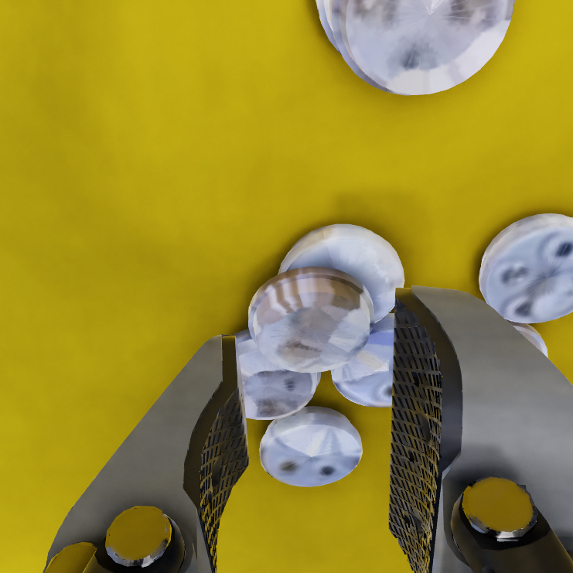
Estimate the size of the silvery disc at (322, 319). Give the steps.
Real size ≈ 2.6 cm
Opposite edges: (248, 319), (375, 319)
Size in the image = 375 - 248 = 127 px
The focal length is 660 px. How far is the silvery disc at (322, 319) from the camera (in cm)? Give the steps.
Depth = focal length × real size / size in the image = 660 × 2.6 / 127 = 13.5 cm
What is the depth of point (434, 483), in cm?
9.4
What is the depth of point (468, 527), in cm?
7.3
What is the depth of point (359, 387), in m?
0.153
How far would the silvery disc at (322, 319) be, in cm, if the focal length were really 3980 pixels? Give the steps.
Depth = focal length × real size / size in the image = 3980 × 2.6 / 127 = 81.5 cm
